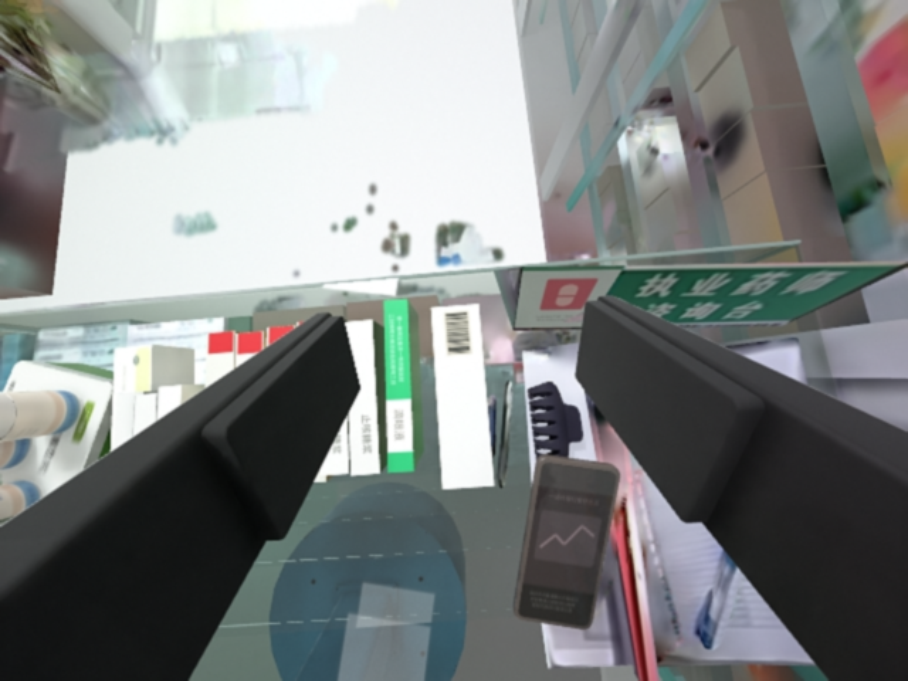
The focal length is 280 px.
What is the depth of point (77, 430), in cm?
26.2
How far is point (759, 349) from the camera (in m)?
0.286
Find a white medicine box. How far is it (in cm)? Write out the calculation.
Location: (467, 380)
Edge pixels: (456, 305), (468, 487)
Apparent size = √((468 - 456)² + (487 - 305)²) = 182 px
Physical size ≈ 13.2 cm
Distance from the camera = focal length × physical size / apparent size = 280 × 13.2 / 182 = 20.3 cm
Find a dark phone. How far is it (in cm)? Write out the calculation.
Location: (585, 517)
Edge pixels: (523, 535), (607, 548)
Apparent size = √((607 - 523)² + (548 - 535)²) = 85 px
Physical size ≈ 7.6 cm
Distance from the camera = focal length × physical size / apparent size = 280 × 7.6 / 85 = 25.0 cm
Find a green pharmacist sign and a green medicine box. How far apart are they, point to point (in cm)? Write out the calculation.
Green pharmacist sign: pixel (539, 311), depth ≈ 27.3 cm
Green medicine box: pixel (407, 444), depth ≈ 23.5 cm
Difference in the image plane ≈ 16.9 cm
Depth difference = 27.3 - 23.5 = 3.8 cm
Distance = √(difference in the image plane² + depth difference²) = √(16.9² + 3.8²) = 17.3 cm
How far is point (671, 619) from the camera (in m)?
0.262
